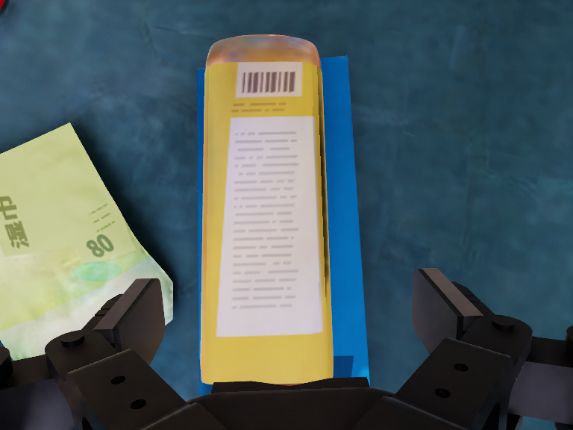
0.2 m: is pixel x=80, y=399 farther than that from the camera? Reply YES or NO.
NO
